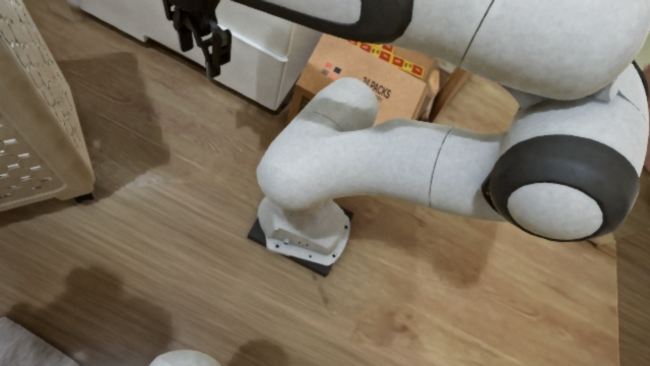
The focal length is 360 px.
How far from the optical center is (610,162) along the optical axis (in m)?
0.263

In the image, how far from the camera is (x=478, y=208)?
409 millimetres

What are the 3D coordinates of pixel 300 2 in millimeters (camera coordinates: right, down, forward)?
(-20, -143, 283)

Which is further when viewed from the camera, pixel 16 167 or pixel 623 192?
pixel 16 167

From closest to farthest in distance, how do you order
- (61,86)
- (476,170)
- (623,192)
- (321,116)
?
(623,192) < (476,170) < (321,116) < (61,86)

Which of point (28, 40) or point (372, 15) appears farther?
point (28, 40)

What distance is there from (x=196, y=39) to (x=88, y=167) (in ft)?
1.241

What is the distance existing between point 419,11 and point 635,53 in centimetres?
15.5

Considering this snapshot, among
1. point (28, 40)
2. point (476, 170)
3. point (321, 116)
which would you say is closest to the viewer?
point (476, 170)

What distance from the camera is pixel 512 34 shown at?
0.857ft

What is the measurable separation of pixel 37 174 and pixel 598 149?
78.6 centimetres

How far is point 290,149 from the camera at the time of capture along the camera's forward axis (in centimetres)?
48.1

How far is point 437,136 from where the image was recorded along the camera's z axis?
1.408 feet

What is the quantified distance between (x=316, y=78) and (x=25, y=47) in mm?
515

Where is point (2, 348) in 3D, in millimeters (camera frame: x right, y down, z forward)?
(-561, 287, 620)

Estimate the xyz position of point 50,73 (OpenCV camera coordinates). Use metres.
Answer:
(-0.488, -0.194, 0.634)

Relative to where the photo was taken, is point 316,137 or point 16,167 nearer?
point 316,137

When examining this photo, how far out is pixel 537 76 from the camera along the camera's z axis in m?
0.276

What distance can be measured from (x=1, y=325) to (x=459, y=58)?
846 mm

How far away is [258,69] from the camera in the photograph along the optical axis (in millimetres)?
862

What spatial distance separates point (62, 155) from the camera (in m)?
0.601

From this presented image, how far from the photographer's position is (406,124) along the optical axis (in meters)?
0.459

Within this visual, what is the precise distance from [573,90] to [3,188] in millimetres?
818
